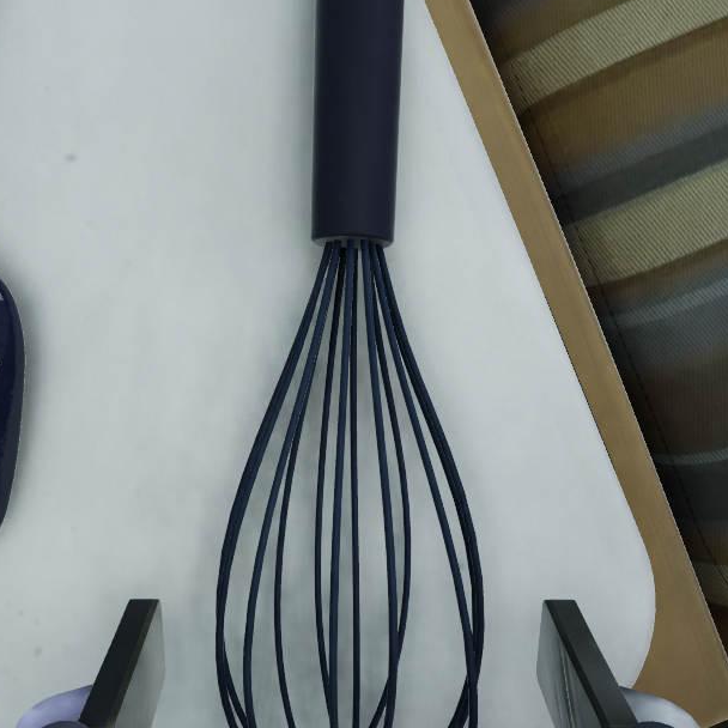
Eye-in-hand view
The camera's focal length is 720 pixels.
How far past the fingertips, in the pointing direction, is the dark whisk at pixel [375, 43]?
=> 3.3 centimeters.
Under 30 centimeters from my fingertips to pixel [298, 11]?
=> Yes.
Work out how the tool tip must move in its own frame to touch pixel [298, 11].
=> 1.4 centimeters left, 14.3 centimeters up, 6.4 centimeters forward.
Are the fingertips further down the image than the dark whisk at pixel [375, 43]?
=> Yes.
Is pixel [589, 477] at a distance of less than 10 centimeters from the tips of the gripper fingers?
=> Yes.
